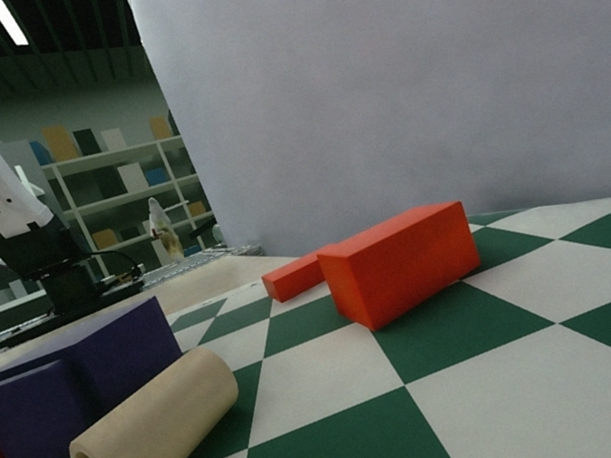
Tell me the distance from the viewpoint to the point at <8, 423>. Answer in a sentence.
Looking through the camera, the point at <8, 423> is about 0.080 m away.
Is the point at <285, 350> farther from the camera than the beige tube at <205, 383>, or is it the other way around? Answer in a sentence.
Between the point at <285, 350> and the beige tube at <205, 383>, the one lying at greater depth is the point at <285, 350>.
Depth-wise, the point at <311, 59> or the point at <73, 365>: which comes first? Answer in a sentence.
Of the two, the point at <311, 59> and the point at <73, 365>, the one nearest the camera is the point at <73, 365>.
